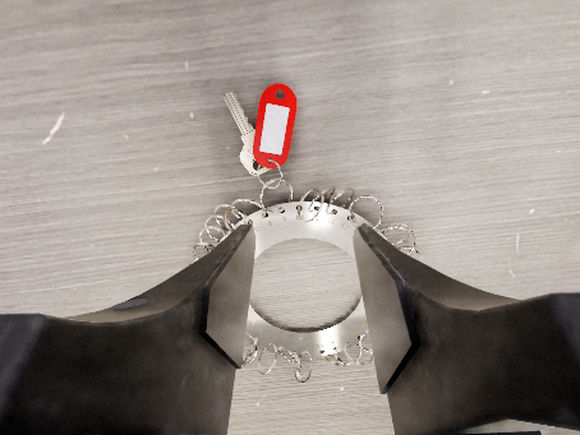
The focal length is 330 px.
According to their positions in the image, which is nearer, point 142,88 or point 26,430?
point 26,430

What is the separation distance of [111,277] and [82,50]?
151mm

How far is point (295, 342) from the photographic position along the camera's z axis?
0.873 feet

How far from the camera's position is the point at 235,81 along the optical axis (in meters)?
0.186

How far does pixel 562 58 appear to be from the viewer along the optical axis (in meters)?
0.176

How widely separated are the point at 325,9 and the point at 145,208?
163 mm

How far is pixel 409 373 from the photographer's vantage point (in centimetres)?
8.6

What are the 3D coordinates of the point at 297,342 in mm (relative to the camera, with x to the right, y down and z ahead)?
(6, 100, 266)

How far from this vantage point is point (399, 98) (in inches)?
7.39

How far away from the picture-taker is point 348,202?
21.3 centimetres

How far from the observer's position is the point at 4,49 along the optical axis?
0.183 m

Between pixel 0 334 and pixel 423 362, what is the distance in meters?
0.075

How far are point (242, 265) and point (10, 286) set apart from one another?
0.230 m

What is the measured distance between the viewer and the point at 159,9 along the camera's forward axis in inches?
6.78

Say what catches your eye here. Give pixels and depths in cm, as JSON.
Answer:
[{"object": "silver keyring", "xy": [297, 226], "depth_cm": 21.8}]

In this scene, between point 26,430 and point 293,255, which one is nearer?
point 26,430

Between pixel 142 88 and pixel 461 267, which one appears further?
pixel 461 267

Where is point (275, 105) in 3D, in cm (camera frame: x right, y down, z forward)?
(-0.8, -6.5, 18.8)
